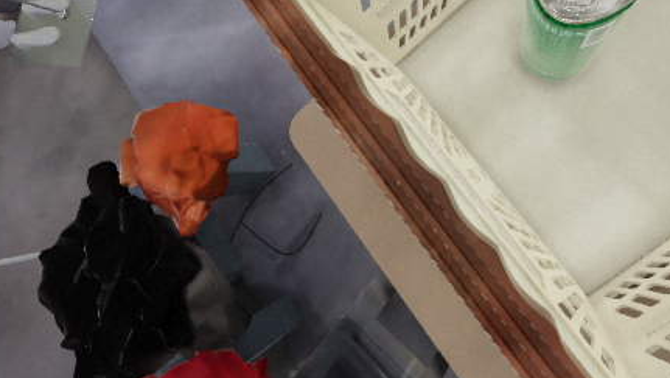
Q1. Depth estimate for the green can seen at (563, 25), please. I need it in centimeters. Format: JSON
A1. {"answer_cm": 15.7}

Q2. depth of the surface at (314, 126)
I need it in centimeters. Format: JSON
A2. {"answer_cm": 37.0}

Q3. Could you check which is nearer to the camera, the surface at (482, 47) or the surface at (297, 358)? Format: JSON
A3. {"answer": "surface at (482, 47)"}

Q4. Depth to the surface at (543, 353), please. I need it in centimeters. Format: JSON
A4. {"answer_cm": 10.5}

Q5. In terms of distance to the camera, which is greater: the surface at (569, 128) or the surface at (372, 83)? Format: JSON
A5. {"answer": "surface at (569, 128)"}

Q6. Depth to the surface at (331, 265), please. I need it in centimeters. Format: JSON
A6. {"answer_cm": 138.5}

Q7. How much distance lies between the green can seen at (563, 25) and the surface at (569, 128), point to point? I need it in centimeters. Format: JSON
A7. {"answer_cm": 13.4}

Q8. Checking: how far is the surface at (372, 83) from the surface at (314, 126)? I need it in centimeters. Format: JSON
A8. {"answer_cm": 21.6}

